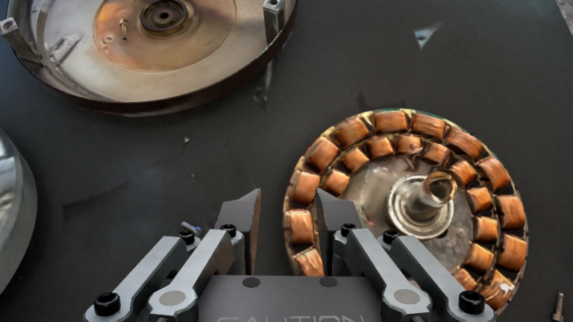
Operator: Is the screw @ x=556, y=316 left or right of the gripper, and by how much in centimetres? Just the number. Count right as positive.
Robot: 17.1
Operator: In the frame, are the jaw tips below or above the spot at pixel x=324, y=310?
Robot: above
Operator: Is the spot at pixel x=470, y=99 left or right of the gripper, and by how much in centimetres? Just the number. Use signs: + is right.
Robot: 13.8
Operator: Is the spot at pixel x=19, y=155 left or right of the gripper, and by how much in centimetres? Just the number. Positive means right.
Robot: -16.8
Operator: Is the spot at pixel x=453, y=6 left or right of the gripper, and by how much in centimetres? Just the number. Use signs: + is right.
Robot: 13.6
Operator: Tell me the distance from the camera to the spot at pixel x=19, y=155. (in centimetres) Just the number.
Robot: 28.4
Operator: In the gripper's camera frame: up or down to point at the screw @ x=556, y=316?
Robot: down
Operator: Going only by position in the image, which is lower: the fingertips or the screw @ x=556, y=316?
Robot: the screw @ x=556, y=316
